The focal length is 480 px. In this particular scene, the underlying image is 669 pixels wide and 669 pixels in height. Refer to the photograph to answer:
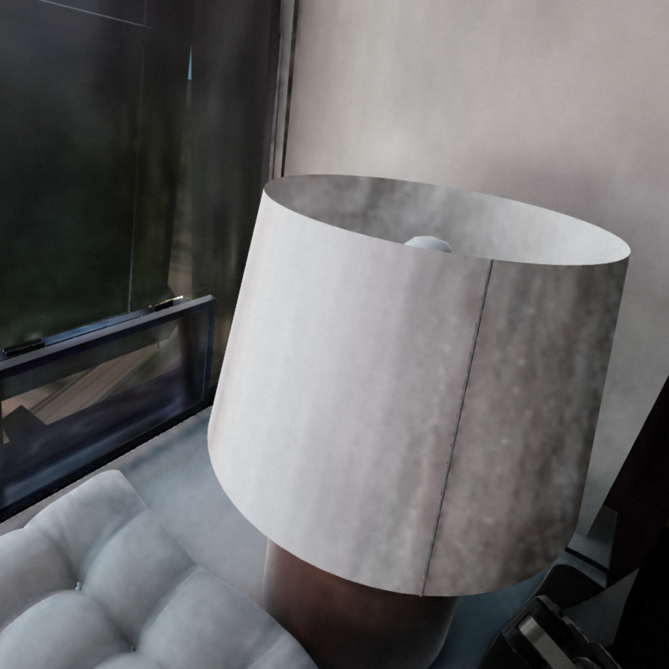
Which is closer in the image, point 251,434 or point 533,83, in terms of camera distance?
point 251,434

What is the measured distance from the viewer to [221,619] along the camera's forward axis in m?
0.324

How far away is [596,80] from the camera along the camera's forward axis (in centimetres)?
40.9

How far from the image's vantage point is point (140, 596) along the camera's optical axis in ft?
1.088

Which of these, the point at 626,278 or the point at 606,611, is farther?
the point at 626,278

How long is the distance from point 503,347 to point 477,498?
7.4 centimetres

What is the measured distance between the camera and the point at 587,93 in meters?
0.414

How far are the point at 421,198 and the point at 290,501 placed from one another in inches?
10.55

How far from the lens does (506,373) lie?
0.702 ft

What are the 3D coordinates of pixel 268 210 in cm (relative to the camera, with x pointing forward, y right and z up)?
(25.6, -3.5, 6.5)

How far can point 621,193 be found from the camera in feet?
1.374

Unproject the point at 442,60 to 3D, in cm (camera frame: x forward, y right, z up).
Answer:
(47.0, 10.4, 26.4)

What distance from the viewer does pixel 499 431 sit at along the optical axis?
8.69 inches

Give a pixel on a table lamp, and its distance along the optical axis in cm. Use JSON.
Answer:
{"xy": [480, 409], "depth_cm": 21.6}

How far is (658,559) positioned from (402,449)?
1830 mm

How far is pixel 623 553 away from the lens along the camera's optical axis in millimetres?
1337

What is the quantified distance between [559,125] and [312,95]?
27.0cm

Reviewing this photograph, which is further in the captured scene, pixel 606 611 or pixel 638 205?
pixel 638 205
